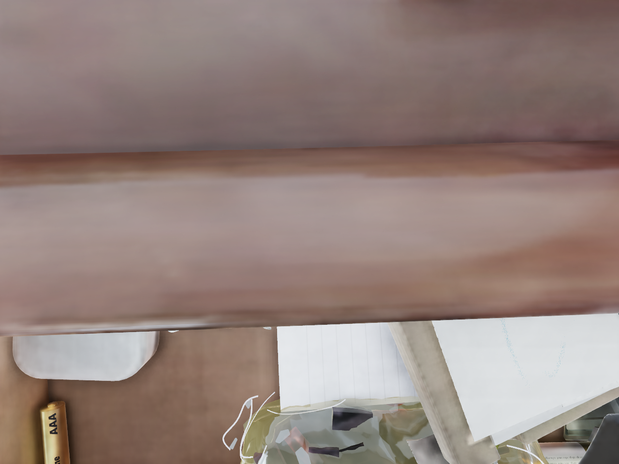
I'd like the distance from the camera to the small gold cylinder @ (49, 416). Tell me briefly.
Estimated at 18.7cm.
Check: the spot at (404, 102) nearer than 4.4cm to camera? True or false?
false
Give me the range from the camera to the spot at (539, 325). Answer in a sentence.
That's 15.7cm.
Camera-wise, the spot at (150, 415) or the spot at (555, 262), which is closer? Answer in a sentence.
The nearer one is the spot at (555, 262).
